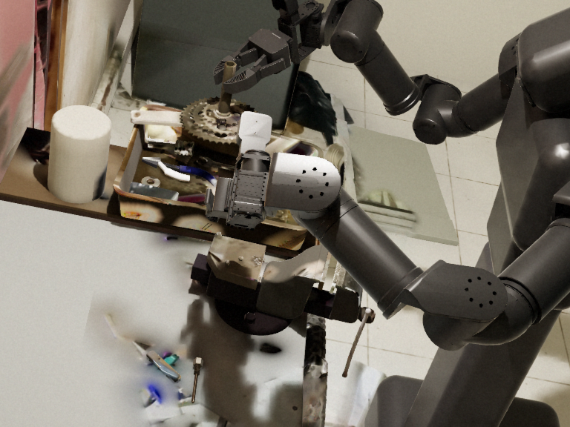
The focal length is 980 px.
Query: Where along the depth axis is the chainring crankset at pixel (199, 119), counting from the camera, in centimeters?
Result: About 194cm
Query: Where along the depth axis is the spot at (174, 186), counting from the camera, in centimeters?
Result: About 196cm
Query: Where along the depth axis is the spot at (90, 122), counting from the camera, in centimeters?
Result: About 181cm
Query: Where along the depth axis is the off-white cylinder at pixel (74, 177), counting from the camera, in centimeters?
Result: About 183cm
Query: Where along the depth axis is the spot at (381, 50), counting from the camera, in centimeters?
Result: About 196cm
